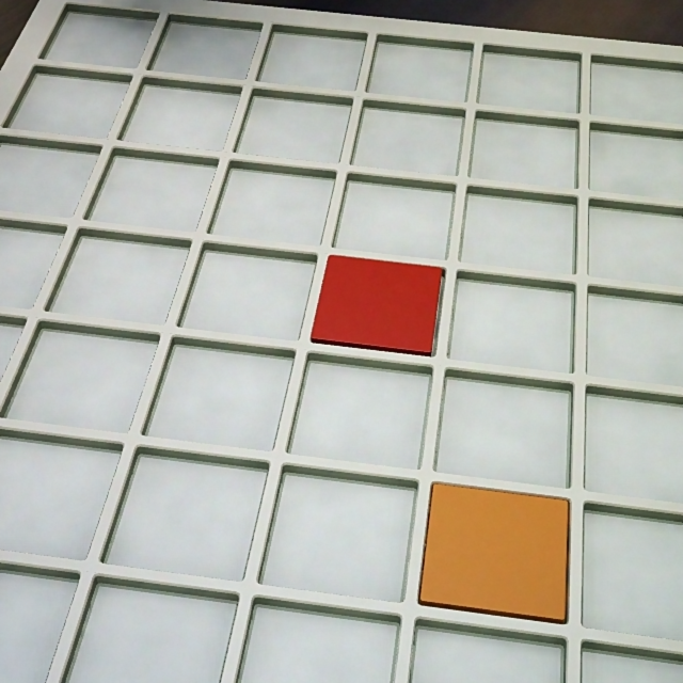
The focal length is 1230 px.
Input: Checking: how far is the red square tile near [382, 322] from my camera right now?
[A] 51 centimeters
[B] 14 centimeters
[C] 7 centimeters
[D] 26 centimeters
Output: [D] 26 centimeters
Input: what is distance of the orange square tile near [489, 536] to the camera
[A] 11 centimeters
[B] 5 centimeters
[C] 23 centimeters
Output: [C] 23 centimeters
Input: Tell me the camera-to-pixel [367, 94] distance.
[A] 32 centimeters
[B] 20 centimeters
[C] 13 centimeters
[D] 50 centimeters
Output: [A] 32 centimeters
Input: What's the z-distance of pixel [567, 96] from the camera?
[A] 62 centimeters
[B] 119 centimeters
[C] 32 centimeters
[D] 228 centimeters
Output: [C] 32 centimeters
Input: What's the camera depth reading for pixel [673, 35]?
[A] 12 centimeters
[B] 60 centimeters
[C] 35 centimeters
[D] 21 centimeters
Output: [C] 35 centimeters
